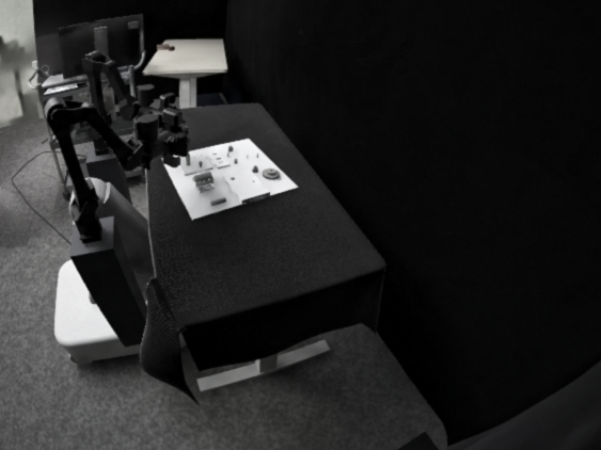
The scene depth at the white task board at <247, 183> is 105 cm.
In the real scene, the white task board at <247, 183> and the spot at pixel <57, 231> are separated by 164 cm, point to point.
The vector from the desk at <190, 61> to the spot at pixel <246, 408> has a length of 226 cm.
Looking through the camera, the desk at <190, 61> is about 207 cm away.
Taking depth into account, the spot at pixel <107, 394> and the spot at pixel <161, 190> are 99 cm apart.
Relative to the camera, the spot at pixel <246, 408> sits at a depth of 122 cm.
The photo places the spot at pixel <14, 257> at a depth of 150 cm.
